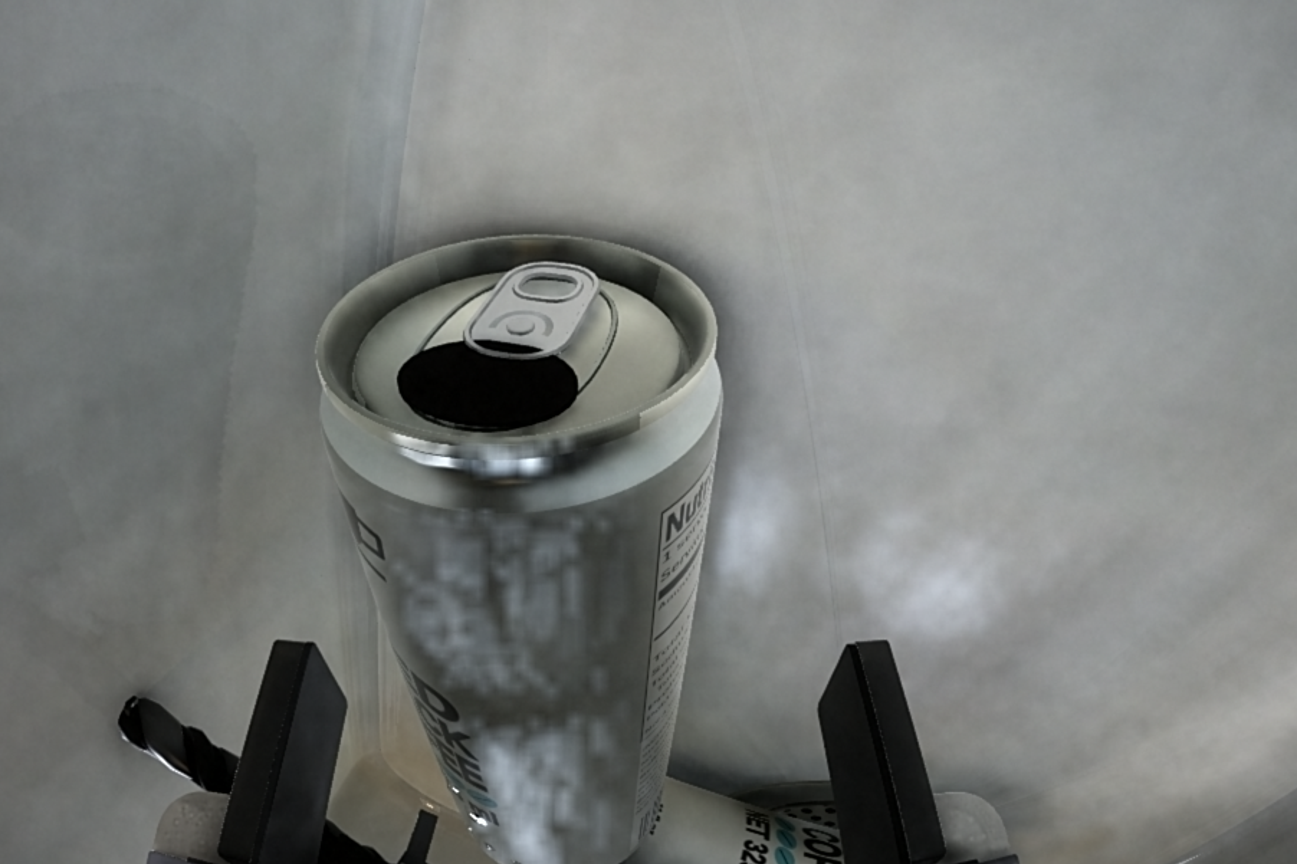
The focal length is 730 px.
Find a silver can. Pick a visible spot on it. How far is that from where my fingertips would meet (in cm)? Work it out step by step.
Where the fingertips would meet: pixel (588, 632), depth ~ 11.7 cm
Silver can: pixel (462, 467), depth ~ 8.0 cm
Forward = object depth - fingertip depth = 8.0 - 11.7 = -3.7 cm
Right of the fingertips ~ -1.3 cm
Down from the fingertips ~ -3.1 cm
Total distance = sqrt(forward**2 + right**2 + down**2) = sqrt((-3.7)**2 + (-1.3)**2 + (-3.1)**2) = 5.0 cm
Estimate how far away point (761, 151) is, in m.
0.103
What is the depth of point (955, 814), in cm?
8.1
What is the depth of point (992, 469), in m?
0.120
